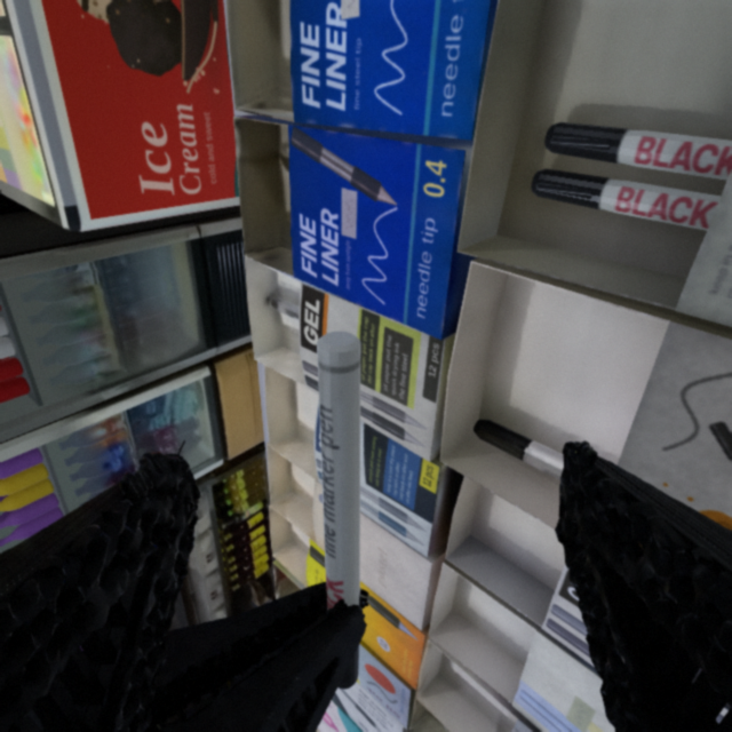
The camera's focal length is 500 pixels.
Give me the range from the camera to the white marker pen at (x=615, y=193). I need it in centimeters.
Roughly 16.2 centimeters
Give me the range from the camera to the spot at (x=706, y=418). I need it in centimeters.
Roughly 14.5 centimeters
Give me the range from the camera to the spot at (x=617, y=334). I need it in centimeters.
Roughly 18.9 centimeters
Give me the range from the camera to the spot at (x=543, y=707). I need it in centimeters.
Roughly 25.5 centimeters
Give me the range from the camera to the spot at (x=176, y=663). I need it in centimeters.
Roughly 12.2 centimeters
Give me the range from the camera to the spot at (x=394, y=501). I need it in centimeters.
Roughly 28.4 centimeters
